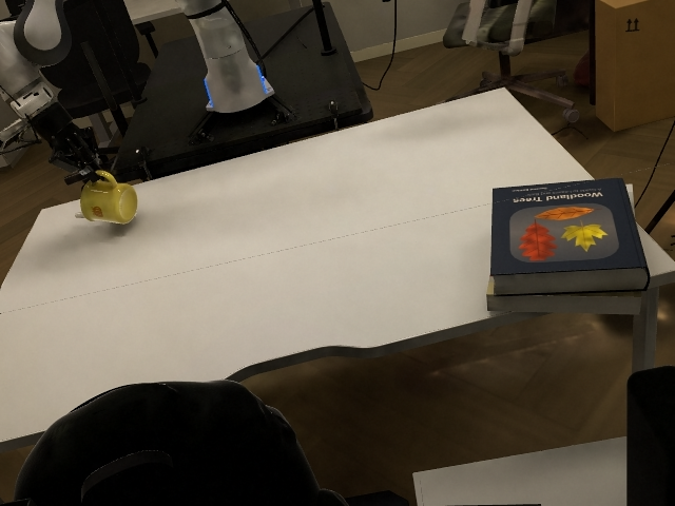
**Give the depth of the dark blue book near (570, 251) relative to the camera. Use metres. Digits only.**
0.94

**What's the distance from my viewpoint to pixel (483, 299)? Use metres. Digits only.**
1.01

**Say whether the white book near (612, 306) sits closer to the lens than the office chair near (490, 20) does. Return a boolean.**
True

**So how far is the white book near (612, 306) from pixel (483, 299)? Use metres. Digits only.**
0.18

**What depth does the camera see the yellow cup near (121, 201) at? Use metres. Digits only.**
1.43

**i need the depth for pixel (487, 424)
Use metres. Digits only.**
1.71

